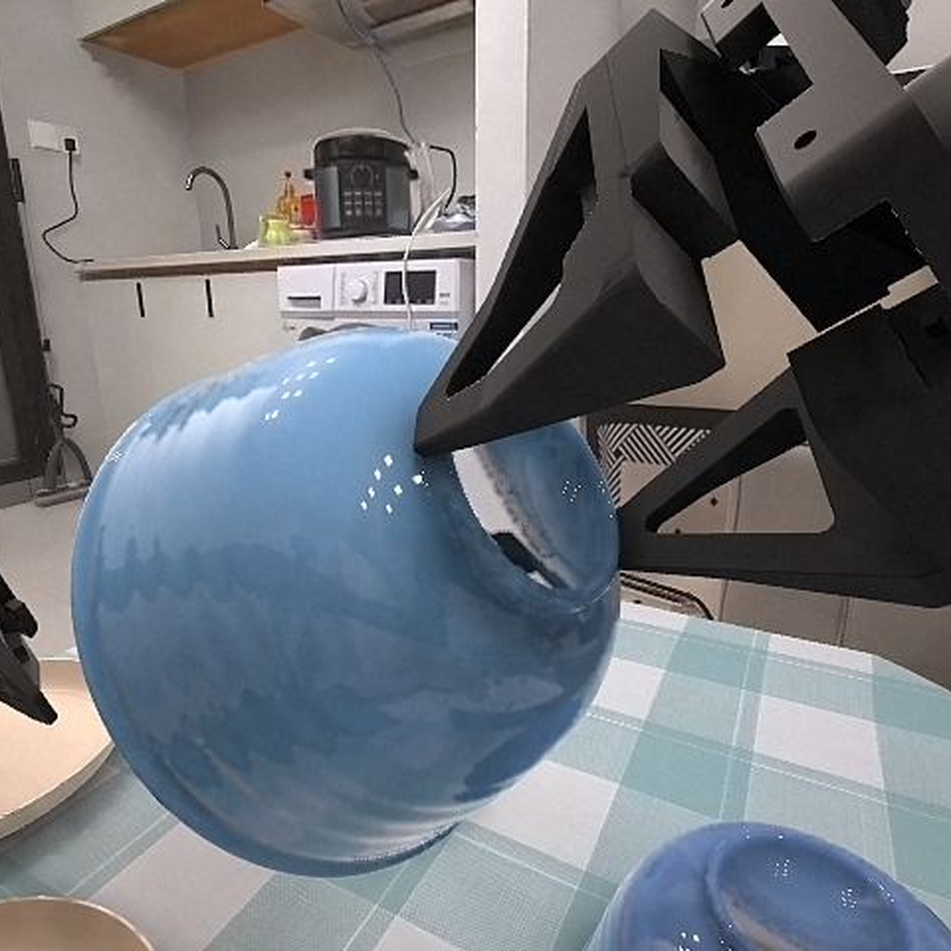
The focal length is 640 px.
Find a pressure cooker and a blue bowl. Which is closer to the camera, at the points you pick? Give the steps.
Pressure cooker: at (351, 175), depth ≈ 174.1 cm
Blue bowl: at (357, 658), depth ≈ 13.3 cm
Depths: 13.3 < 174.1
Closer to the camera: blue bowl
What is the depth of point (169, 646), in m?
0.145
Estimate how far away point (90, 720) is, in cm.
48.9
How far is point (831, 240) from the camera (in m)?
0.121
